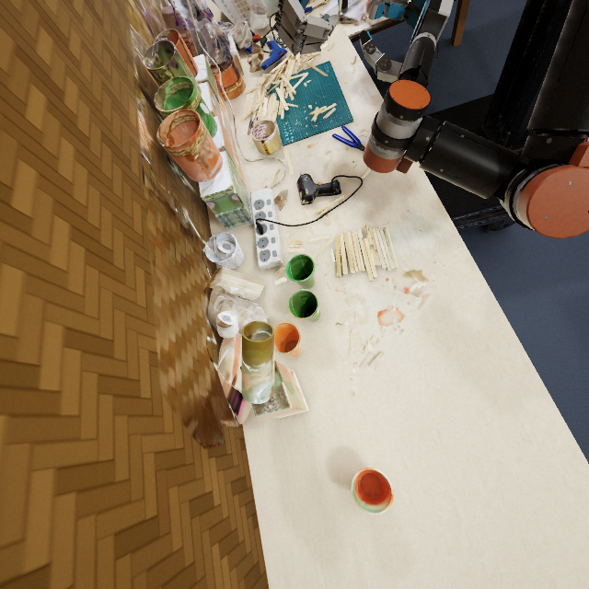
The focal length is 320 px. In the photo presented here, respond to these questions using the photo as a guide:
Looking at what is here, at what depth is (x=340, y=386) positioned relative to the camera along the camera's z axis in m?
0.698

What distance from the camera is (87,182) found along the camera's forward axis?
474 mm

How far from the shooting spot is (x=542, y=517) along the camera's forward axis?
0.542 metres

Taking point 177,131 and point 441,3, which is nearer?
point 441,3

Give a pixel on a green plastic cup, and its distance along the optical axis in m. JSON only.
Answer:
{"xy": [297, 268], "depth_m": 0.781}

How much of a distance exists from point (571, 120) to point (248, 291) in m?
0.633

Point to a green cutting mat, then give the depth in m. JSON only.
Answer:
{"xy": [290, 126], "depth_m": 1.011}

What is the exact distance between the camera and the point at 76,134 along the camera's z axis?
1.591 ft

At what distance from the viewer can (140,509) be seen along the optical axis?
37.5 cm

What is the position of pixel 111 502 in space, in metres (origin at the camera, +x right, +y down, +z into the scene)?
(-0.197, 0.225, 0.342)

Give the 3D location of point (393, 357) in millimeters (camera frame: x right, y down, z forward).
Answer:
(217, 138, 693)

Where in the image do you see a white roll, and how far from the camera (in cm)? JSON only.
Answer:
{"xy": [225, 329], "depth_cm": 66.5}

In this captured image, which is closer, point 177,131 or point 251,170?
point 177,131

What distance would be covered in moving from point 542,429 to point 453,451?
16.4 centimetres

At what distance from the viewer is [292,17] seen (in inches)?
26.30

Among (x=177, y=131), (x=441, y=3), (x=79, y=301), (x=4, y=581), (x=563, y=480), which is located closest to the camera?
(x=4, y=581)

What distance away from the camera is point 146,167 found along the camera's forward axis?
67.7 cm

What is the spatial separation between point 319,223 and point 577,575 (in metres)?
0.831

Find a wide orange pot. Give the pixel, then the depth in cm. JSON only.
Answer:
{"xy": [204, 160], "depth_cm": 71.4}

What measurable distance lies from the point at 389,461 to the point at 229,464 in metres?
0.314

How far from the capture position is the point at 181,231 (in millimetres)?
745
